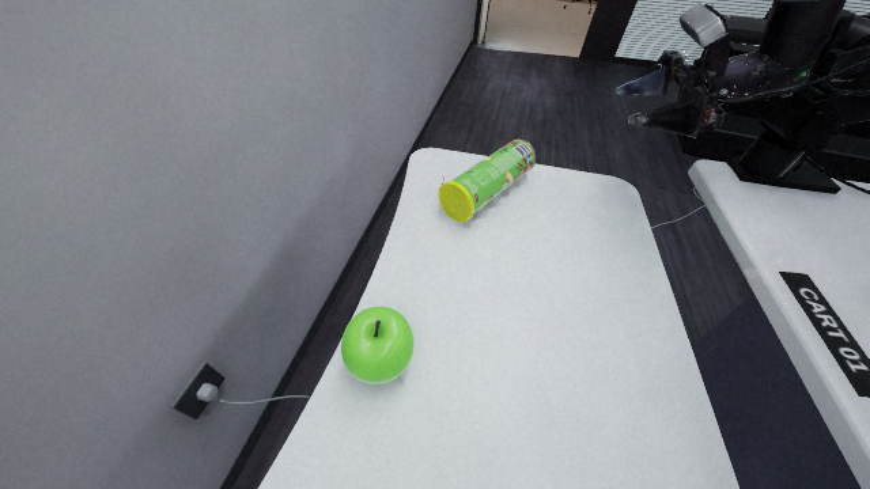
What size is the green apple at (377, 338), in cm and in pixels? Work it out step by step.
Physical size ≈ 7.8 cm
Opposite edges: (377, 305), (377, 382)
Size in the image = 382 − 305 = 77 px
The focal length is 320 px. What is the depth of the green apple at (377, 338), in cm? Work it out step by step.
Depth = focal length × physical size ÷ size in the image = 320 × 7.8 ÷ 77 = 32.4 cm
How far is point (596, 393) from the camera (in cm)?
37.1
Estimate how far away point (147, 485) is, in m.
0.57
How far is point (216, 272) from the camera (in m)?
0.62
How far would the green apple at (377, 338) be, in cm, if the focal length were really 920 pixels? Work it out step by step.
Depth = focal length × physical size ÷ size in the image = 920 × 7.8 ÷ 77 = 93.2 cm
